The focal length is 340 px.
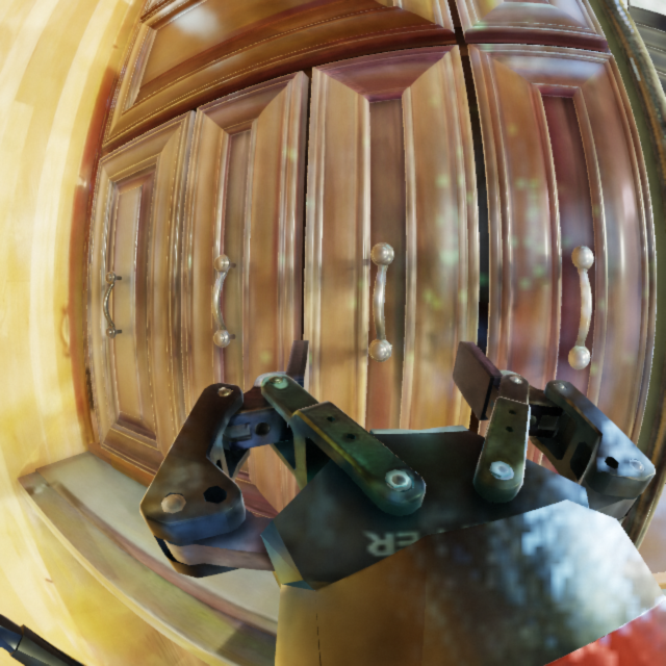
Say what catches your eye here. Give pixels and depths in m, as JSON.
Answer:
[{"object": "brown wooden panel", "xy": [244, 136], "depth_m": 0.338}]

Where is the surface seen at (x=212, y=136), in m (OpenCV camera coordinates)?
(-0.142, -0.232, 0.342)

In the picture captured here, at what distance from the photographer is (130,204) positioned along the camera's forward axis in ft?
1.342

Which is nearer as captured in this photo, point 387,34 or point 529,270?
point 529,270

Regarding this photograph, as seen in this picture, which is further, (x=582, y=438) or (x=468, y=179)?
(x=468, y=179)

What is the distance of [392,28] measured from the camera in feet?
0.828

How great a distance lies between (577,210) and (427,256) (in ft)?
0.458

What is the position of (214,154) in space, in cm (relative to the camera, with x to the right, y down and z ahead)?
(-13.6, -20.6, 34.3)

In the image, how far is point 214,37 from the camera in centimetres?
33.8

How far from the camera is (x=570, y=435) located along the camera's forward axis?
4.11 inches

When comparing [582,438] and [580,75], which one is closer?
[582,438]

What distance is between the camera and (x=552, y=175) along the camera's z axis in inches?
8.59

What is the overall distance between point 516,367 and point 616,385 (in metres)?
0.093

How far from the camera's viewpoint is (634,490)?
6.4cm

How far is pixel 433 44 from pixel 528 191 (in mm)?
193

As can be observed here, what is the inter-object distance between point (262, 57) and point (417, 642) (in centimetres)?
47.1

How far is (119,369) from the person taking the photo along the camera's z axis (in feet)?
1.445

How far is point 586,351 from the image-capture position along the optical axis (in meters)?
0.210
